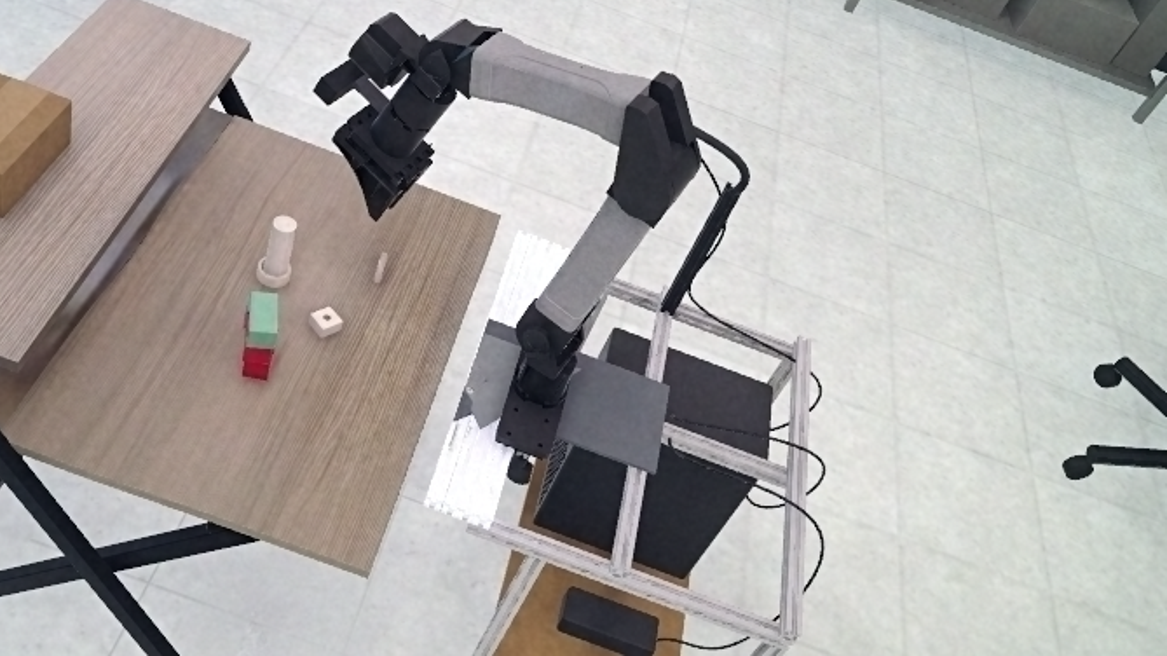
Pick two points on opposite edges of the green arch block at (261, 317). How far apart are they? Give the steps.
Physical size ~ 6.7 cm
Endpoints: (261, 291), (261, 348)
Size in the image = 348 - 291 = 57 px
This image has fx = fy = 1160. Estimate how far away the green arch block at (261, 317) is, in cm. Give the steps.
Depth = focal length * physical size / size in the image = 1160 * 6.7 / 57 = 136.4 cm
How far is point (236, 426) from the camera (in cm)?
129.8
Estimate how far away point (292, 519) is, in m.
1.235
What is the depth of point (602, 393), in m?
1.498
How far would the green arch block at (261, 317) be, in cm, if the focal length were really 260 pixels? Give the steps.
Depth = focal length * physical size / size in the image = 260 * 6.7 / 57 = 30.6 cm
